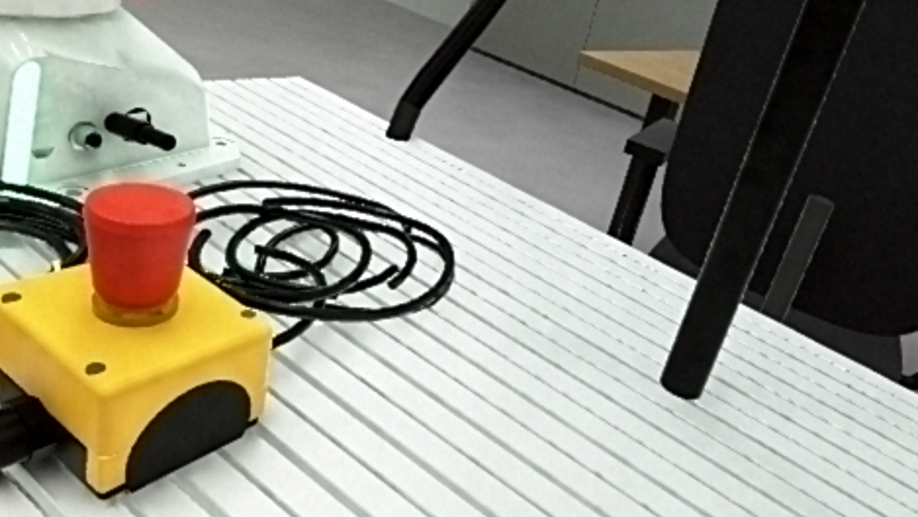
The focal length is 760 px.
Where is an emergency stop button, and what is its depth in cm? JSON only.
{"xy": [126, 361], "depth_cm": 27.1}
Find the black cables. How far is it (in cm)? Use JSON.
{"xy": [441, 282], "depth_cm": 40.5}
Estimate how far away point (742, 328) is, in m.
0.553
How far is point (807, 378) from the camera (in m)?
0.512
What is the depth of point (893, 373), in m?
1.258
